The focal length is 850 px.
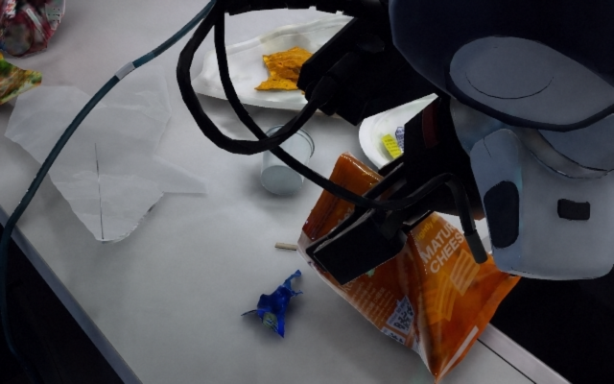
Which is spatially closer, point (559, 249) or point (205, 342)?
point (559, 249)

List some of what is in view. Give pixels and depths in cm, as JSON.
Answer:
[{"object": "corn chip", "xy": [287, 86], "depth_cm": 89.1}]

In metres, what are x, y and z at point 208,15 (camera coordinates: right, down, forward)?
(-0.044, -0.079, 0.379)

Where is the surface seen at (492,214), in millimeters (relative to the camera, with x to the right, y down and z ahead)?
(92, 11, 417)

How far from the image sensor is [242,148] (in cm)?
37.2

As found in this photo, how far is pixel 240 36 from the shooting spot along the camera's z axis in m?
1.003

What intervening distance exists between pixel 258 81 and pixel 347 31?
1.608ft

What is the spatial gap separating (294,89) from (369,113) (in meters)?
0.474

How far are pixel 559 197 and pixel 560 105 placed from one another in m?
0.087

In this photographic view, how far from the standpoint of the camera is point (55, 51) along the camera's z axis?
1018 millimetres

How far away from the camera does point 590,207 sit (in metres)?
0.418

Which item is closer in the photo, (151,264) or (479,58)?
(479,58)

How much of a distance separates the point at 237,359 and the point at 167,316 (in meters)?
0.074

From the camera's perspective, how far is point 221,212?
0.742 metres

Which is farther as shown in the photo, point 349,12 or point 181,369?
point 181,369

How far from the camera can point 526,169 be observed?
1.314 ft

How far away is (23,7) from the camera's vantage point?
1.029 meters

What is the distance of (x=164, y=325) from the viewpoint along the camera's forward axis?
2.098ft
